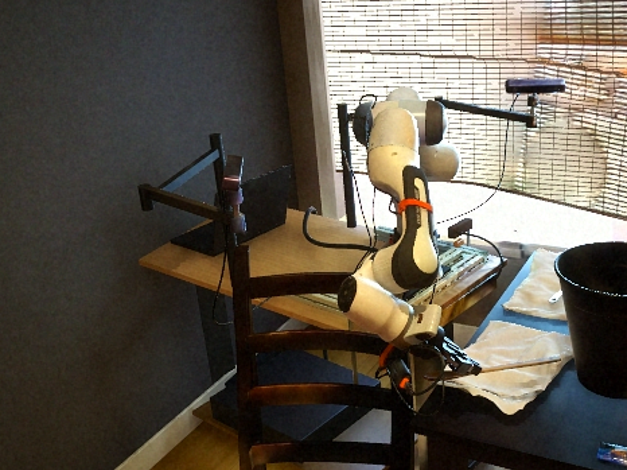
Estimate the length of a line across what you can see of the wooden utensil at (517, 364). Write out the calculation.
Physical span ≈ 17.7 cm
Endpoints: (481, 370), (560, 358)
Span in the image = √((560 − 481)² + (370 − 358)²) = 80 px
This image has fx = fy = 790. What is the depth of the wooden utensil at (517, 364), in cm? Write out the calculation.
Distance = focal length × physical span / span in the image = 790 × 17.7 / 80 = 174.8 cm
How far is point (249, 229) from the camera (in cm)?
269.1
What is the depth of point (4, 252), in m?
2.174
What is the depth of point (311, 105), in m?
3.283
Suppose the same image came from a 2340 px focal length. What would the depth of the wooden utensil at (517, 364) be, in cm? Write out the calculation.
Distance = focal length × physical span / span in the image = 2340 × 17.7 / 80 = 517.7 cm
